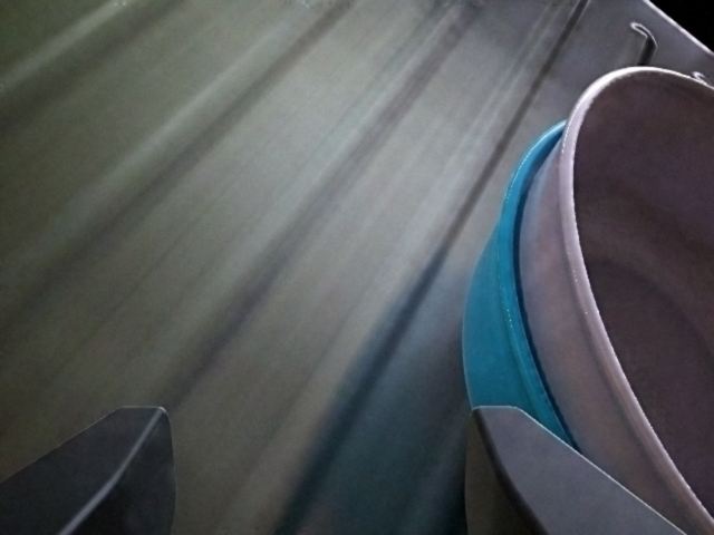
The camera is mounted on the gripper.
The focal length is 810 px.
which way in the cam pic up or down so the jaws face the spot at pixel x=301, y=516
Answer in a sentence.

To aim directly at the spot at pixel x=301, y=516, the end effector must shift, in its own camera frame, down.

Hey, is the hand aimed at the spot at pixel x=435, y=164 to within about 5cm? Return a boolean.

true

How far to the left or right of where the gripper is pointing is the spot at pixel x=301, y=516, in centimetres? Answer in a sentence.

Relative to the jaws, the side-to-side position of the spot at pixel x=301, y=516 is 0.7cm left.

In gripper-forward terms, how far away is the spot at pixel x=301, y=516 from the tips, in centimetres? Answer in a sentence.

The forward offset of the spot at pixel x=301, y=516 from the gripper's fingertips along the tool axis is 5.4cm.

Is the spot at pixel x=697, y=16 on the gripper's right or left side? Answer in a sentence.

To grasp the spot at pixel x=697, y=16, the jaws have to slide right.

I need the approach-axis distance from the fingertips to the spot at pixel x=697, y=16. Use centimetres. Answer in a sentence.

In the pointing direction, the distance still to close between the jaws and the spot at pixel x=697, y=16 is 38.9cm.

